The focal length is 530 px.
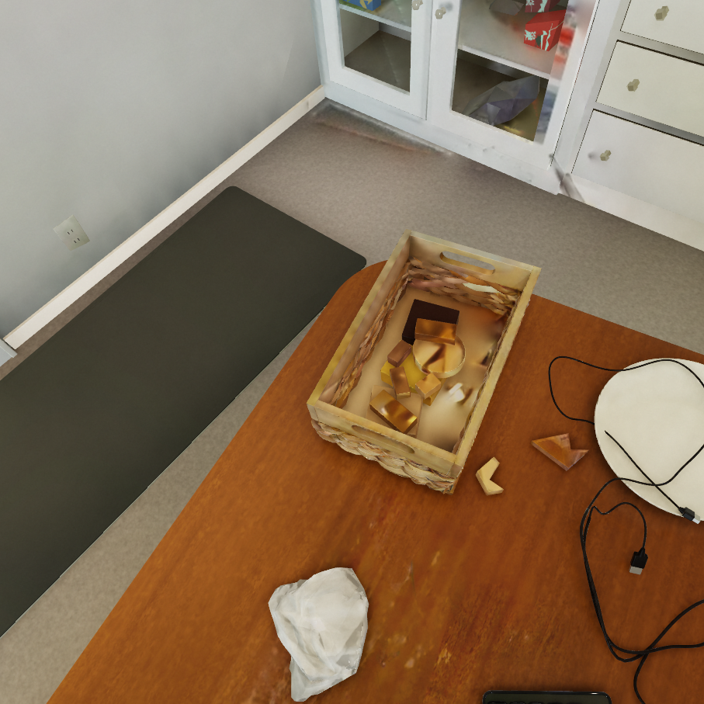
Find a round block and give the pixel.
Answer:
[449, 362]

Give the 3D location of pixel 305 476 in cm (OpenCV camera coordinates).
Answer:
(-6.3, 16.9, 71.1)

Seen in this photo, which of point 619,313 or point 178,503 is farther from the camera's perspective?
point 619,313

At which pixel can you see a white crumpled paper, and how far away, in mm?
(330,613), 584 mm

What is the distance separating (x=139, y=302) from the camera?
187.4 cm

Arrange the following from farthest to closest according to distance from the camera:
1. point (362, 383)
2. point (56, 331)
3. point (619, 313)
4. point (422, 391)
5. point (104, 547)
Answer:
point (56, 331) → point (619, 313) → point (104, 547) → point (362, 383) → point (422, 391)

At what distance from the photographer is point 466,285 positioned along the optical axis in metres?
0.791

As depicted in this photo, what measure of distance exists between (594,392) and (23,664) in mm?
1478

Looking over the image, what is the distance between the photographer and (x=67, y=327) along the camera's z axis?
1840 mm

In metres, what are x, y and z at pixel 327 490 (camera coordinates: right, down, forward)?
(-0.033, 0.184, 0.699)

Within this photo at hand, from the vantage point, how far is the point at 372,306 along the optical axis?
0.715m

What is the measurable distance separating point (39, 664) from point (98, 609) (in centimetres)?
17.2

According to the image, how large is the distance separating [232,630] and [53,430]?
50.45 inches

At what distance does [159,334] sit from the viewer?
70.63 inches

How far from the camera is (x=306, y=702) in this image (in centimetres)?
57.4

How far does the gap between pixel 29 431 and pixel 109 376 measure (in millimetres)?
283

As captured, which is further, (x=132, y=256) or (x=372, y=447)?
(x=132, y=256)

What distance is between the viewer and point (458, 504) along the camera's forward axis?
0.676 m

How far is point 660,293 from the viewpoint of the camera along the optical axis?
68.59 inches
